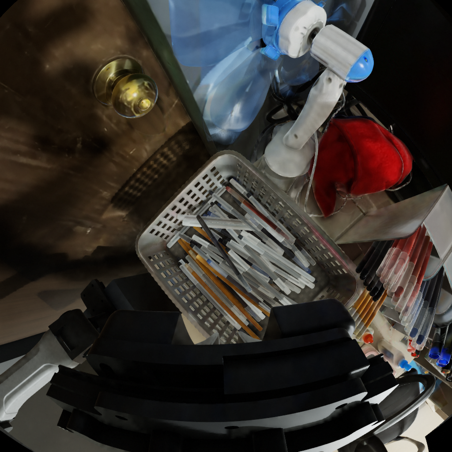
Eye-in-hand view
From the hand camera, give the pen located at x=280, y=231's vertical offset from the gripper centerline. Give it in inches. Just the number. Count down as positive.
-0.5
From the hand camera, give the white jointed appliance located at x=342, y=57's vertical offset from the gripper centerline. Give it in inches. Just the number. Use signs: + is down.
-9.1
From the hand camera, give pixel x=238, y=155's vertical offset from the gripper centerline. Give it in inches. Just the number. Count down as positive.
-4.8
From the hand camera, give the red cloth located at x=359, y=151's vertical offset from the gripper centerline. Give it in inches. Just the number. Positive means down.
-5.5
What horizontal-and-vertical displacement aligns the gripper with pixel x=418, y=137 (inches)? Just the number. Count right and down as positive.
(+12.5, -7.3)
